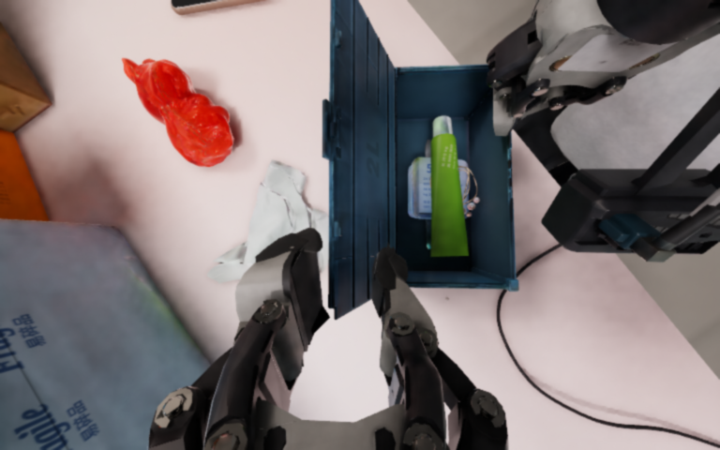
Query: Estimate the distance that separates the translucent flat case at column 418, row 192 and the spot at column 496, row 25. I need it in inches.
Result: Around 53.2 in, point to point.
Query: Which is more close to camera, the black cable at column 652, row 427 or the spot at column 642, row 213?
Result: Closer: the spot at column 642, row 213
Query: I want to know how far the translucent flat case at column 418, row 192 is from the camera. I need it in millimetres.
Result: I'd say 251 mm.
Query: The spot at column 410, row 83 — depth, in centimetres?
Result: About 22.8 cm.
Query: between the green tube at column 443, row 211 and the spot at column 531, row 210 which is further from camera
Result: I think the spot at column 531, row 210.
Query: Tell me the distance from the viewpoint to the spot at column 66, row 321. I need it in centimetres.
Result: 20.2 cm or so.
